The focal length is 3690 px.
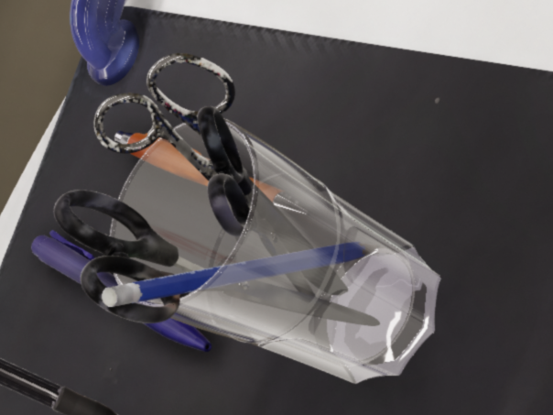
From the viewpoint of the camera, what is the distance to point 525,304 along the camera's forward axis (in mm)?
1430

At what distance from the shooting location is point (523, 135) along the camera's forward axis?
1.465 metres

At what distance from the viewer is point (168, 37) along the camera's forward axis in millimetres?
1639

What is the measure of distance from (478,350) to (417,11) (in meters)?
0.169

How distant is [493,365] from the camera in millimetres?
1430

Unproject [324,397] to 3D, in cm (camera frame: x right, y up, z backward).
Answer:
(1.9, -7.7, -148.9)

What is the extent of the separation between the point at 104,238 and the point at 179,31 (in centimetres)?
27.3

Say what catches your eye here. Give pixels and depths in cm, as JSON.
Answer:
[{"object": "steel scissors", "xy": [167, 131], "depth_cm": 140.6}, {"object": "blue writing utensil", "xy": [164, 289], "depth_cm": 136.4}, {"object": "purple pen", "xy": [59, 255], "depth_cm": 161.7}, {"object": "black scissors", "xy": [113, 250], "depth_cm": 137.8}, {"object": "blue curved tube", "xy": [97, 38], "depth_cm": 164.7}]

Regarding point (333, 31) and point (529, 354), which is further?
point (333, 31)

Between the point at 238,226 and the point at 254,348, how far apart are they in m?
0.164

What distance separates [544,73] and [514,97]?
16mm

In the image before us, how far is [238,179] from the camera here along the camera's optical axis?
1393 mm

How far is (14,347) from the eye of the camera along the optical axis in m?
1.635

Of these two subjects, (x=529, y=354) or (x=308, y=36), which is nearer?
(x=529, y=354)

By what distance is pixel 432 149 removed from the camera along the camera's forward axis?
1.497m

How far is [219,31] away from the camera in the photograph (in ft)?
5.301

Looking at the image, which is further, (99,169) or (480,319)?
(99,169)

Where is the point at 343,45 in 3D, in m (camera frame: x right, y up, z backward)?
(0.028, 0.068, -1.557)
